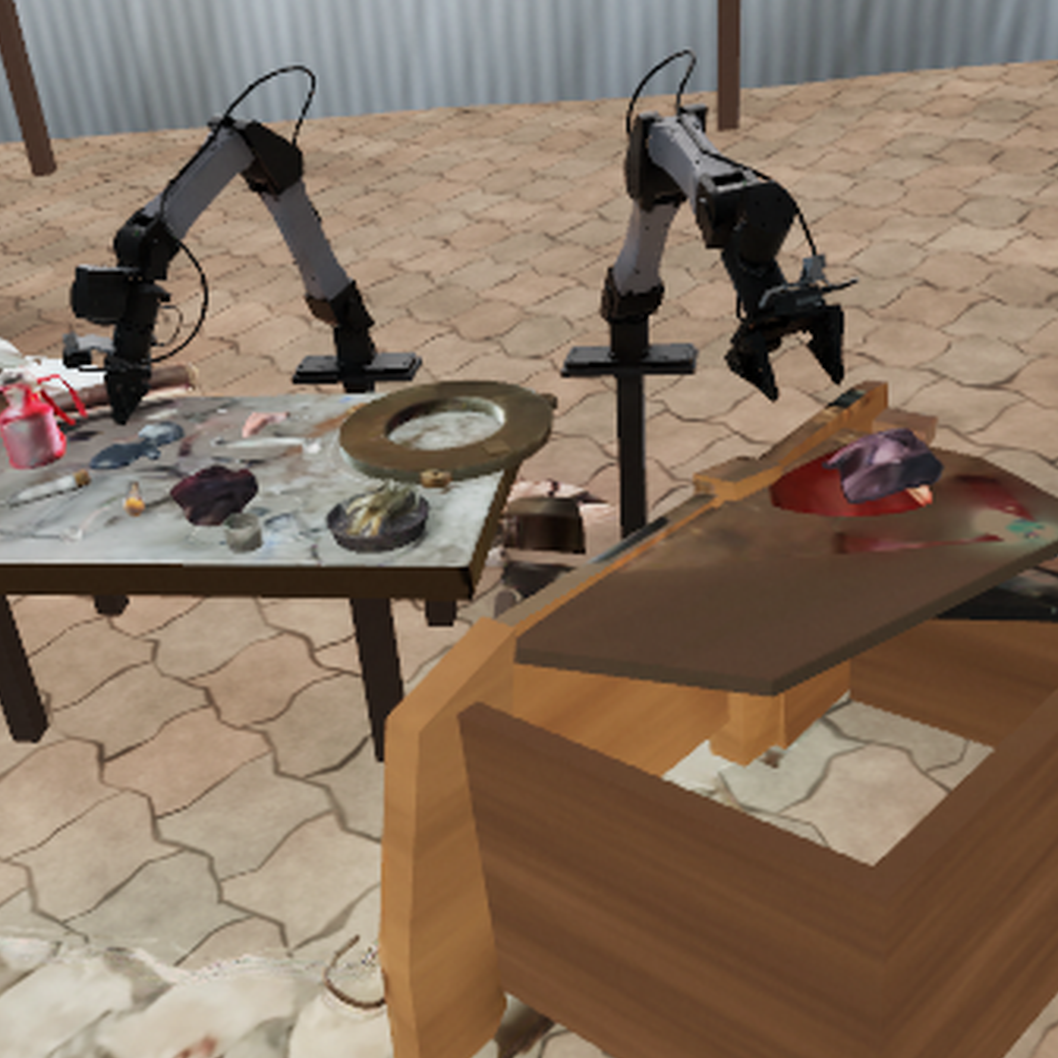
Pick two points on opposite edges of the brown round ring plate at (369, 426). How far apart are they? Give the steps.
Actual span ≈ 32.3 cm
Edge pixels: (336, 434), (550, 434)
Apparent span = 550 - 336 = 214 px
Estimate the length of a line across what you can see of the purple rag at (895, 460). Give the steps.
Actual span ≈ 11.3 cm
Edge pixels: (841, 475), (931, 451)
Apparent span = √((931 - 841)² + (475 - 451)²) = 93 px
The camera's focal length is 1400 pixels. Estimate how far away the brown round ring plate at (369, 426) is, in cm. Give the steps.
Depth = focal length · actual span / apparent span = 1400 · 32.3 / 214 = 211.3 cm
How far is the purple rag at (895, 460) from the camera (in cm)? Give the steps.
Depth = focal length · actual span / apparent span = 1400 · 11.3 / 93 = 170.1 cm
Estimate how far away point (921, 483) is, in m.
1.60
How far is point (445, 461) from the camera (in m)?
1.99
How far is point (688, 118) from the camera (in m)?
1.82
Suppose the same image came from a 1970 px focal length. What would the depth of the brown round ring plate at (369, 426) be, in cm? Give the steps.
Depth = focal length · actual span / apparent span = 1970 · 32.3 / 214 = 297.3 cm
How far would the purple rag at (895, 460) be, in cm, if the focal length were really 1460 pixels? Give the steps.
Depth = focal length · actual span / apparent span = 1460 · 11.3 / 93 = 177.4 cm
